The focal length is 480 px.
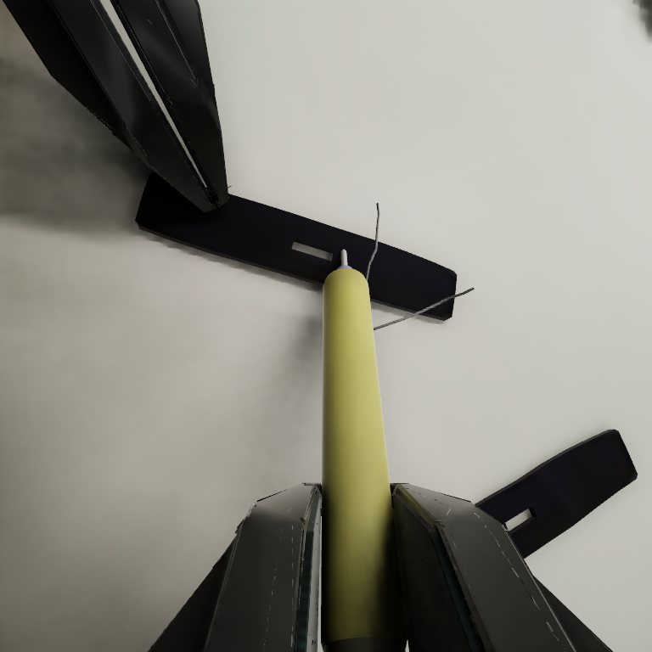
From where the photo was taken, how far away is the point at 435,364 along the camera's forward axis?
0.142 metres

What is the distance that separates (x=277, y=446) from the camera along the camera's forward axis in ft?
0.401

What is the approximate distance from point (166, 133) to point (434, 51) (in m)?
0.114

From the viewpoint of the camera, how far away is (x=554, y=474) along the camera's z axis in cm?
14.3

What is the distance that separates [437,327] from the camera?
0.145 m

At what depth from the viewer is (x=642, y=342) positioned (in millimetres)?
169

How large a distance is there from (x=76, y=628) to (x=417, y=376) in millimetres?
101

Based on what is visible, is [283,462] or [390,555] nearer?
[390,555]

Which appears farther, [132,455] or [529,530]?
[529,530]

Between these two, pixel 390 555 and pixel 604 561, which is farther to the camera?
pixel 604 561

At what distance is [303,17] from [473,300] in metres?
0.108

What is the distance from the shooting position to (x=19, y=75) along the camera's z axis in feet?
0.406

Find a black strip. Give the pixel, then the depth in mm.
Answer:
(604,454), 150 mm

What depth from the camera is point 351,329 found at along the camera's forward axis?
10.4 cm

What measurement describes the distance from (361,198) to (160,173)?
2.42 inches

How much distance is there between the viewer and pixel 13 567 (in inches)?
3.93

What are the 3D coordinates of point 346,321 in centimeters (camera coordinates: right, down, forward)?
(0.5, -0.1, 10.6)

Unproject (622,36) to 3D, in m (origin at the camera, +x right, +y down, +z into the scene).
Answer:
(0.129, -0.126, 0.207)
